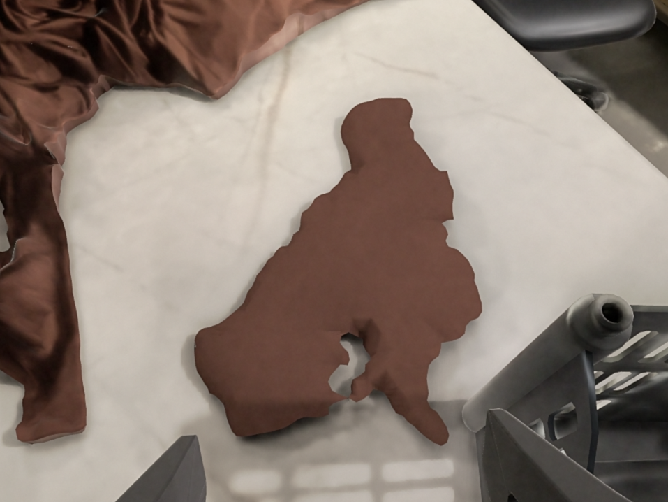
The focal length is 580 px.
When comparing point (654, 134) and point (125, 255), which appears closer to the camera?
point (125, 255)

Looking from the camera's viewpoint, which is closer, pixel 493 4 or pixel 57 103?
pixel 57 103

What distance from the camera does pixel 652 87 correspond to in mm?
1704

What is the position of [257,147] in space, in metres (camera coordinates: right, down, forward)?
(-0.059, -0.079, 0.448)

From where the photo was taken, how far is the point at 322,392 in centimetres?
34.6

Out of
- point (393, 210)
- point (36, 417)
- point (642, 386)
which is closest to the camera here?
point (642, 386)

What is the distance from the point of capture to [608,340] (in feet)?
0.671

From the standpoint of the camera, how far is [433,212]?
40.3 centimetres

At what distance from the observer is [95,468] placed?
339mm

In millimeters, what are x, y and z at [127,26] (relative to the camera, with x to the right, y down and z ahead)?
(-159, -173, 446)

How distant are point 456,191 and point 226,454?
0.804ft

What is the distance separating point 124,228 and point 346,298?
16.9 centimetres

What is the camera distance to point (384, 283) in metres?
0.370

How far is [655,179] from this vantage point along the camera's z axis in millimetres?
447

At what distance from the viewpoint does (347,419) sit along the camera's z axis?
357mm

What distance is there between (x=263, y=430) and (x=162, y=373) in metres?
0.077

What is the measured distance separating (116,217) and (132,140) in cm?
6.9
